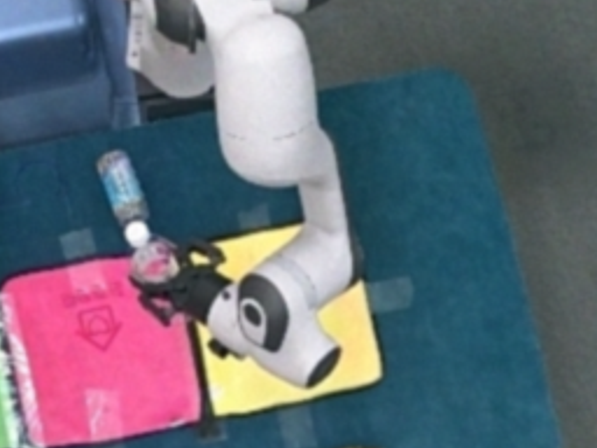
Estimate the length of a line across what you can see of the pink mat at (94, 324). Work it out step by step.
Physical size: about 35.0 cm
Endpoints: (66, 233), (131, 438)
Size in the image = sqrt((131 - 66)^2 + (438 - 233)^2) = 215 px
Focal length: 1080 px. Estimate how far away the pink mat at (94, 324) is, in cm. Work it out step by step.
Distance = focal length * physical size / size in the image = 1080 * 35.0 / 215 = 175.8 cm
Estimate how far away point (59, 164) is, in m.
1.776
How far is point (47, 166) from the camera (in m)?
1.775
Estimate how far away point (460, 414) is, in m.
1.731
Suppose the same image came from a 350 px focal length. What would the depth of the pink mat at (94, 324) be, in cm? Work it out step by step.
Distance = focal length * physical size / size in the image = 350 * 35.0 / 215 = 57.0 cm
